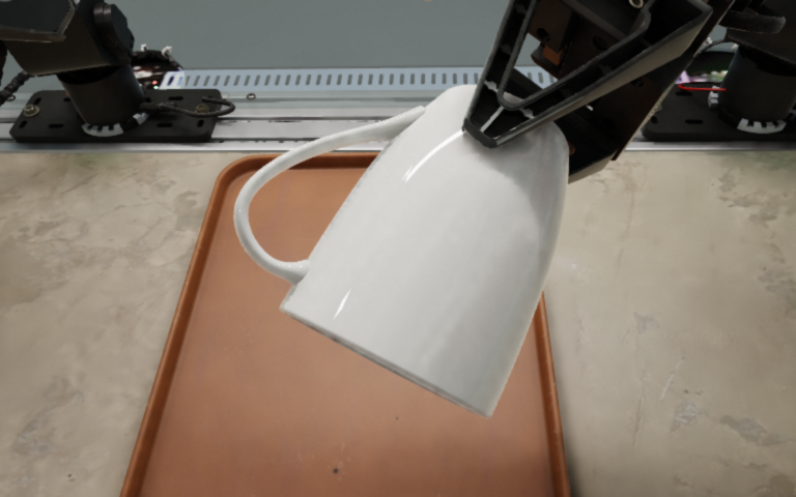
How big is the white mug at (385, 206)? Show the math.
Real span ≈ 9.9 cm
Edge pixels: (278, 156), (545, 282)
Span in the image = sqrt((545 - 278)^2 + (282 - 156)^2) = 295 px
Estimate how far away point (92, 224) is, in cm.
52.6
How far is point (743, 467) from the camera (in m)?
0.375
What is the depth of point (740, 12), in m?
0.248
